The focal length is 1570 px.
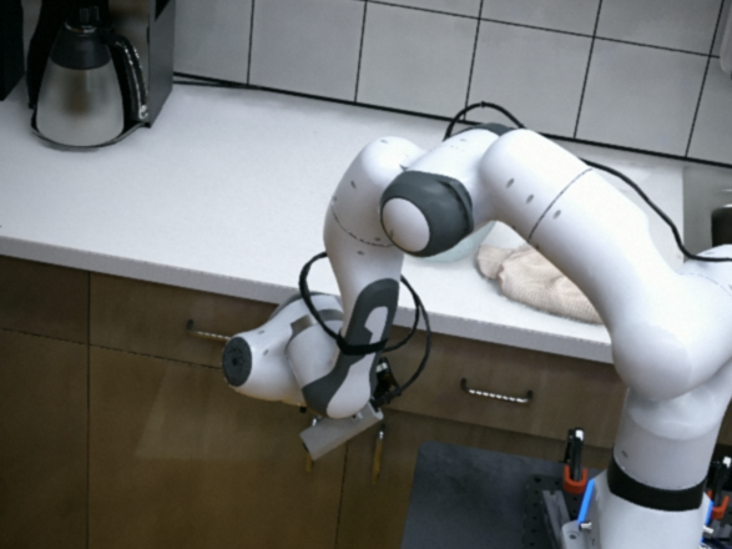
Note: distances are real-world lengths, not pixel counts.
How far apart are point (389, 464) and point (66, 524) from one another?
59.8cm

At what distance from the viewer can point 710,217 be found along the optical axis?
2.65 m

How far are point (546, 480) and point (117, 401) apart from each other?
0.81 m

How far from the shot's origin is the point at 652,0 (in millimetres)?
2667

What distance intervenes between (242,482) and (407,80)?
2.548 feet

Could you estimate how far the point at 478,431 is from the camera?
2.46 m

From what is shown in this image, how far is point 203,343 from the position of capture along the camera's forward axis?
2463 millimetres

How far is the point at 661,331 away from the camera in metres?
1.62

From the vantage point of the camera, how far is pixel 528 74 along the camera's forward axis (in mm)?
2775

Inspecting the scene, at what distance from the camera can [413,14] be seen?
2752mm

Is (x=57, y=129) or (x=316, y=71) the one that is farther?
(x=316, y=71)

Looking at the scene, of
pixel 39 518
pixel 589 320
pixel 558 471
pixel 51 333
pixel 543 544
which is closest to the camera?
pixel 543 544

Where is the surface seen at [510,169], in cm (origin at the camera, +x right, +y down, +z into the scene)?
(16.0, -11.7, 174.4)

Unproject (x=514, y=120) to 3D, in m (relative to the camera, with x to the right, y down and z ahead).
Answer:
(0.175, -0.182, 1.860)

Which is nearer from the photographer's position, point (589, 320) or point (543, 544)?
point (543, 544)

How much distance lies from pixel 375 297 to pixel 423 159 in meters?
0.23

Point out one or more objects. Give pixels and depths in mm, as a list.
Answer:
- coffee carafe [87, 101]: 2562 mm

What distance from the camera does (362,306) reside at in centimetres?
197.8
